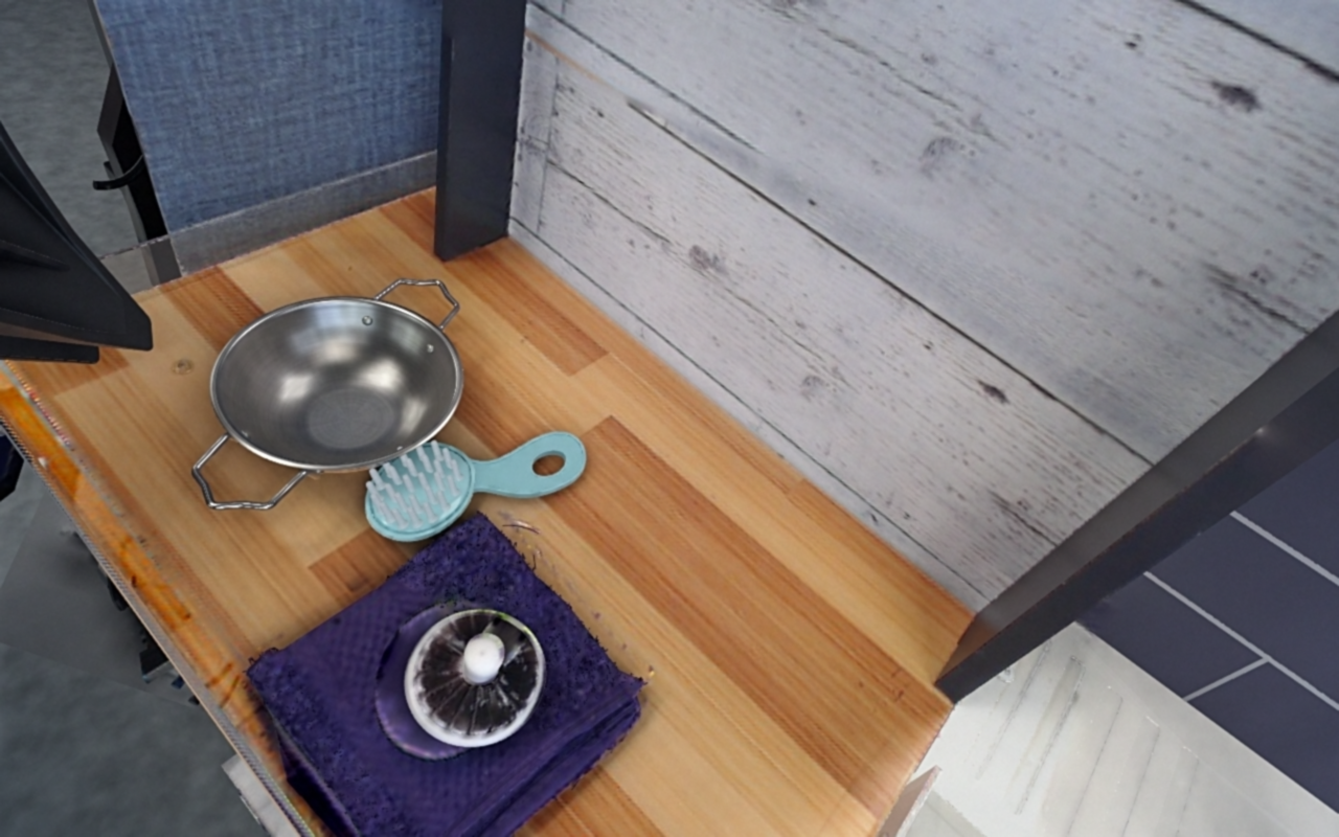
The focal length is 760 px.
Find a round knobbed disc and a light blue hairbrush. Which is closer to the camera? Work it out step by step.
Round knobbed disc: pixel (469, 657), depth: about 24.7 cm
Light blue hairbrush: pixel (404, 500), depth: about 30.9 cm
Depths: 24.7 < 30.9
Closer: round knobbed disc
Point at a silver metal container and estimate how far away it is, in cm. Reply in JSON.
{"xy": [408, 385], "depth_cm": 35.7}
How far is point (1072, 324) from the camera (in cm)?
26.2
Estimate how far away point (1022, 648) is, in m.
0.284
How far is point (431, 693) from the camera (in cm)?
25.6
